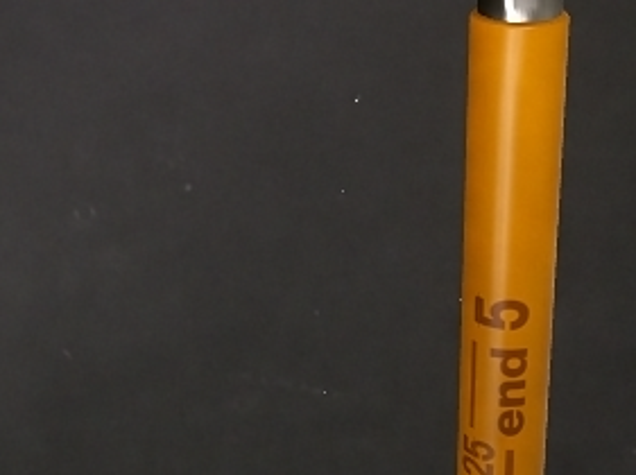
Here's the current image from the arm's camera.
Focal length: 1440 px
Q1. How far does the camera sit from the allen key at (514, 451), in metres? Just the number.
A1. 0.123

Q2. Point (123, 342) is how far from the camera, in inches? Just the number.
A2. 12.6

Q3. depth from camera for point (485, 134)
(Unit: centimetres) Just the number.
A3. 11.3

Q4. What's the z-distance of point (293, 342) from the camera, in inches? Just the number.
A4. 12.5

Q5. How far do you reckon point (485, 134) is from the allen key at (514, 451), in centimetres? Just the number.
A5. 2.9

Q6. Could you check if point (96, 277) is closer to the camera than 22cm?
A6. no

